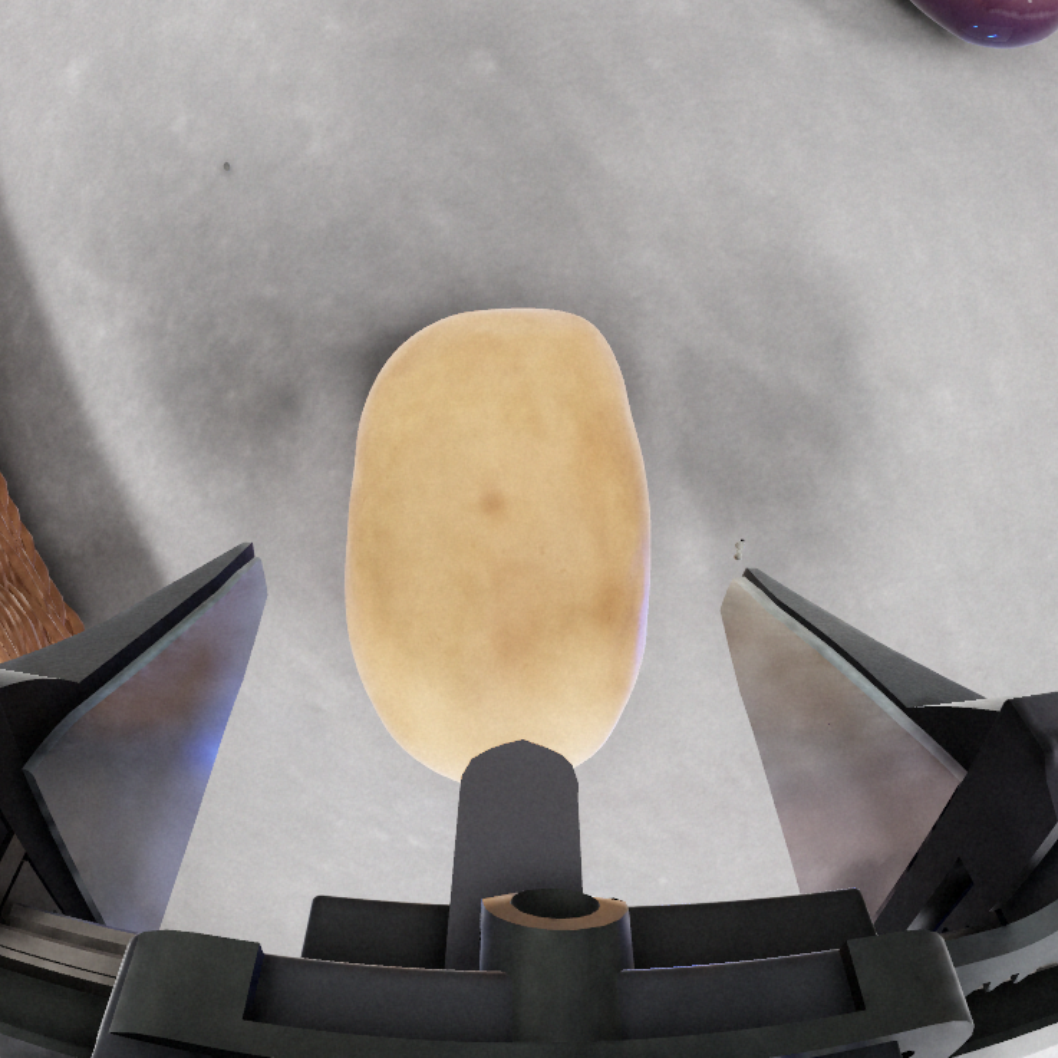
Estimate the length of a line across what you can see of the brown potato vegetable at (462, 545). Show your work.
Physical size ≈ 5.1 cm
Edge pixels: (346, 545), (650, 545)
Size in the image = 650 - 346 = 304 px
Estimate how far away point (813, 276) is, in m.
0.156
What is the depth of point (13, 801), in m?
0.062
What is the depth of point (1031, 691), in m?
0.164
